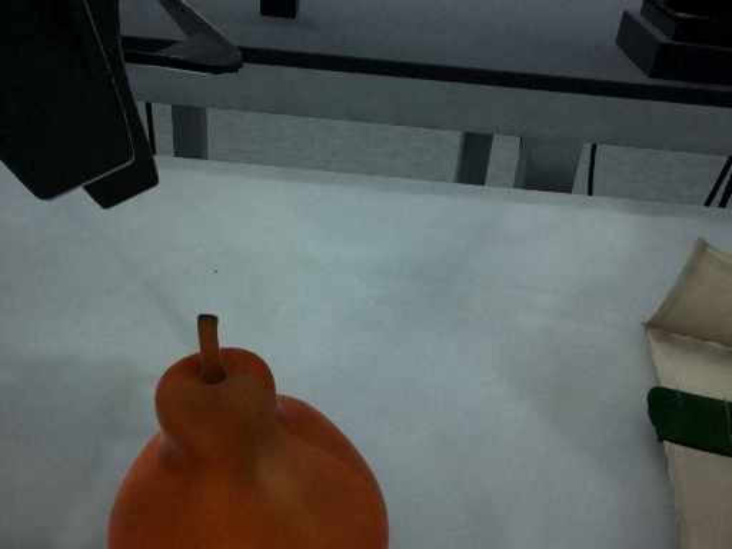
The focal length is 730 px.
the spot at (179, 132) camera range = 1011 mm
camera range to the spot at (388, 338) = 366 mm
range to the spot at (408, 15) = 669 mm
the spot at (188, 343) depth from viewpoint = 348 mm
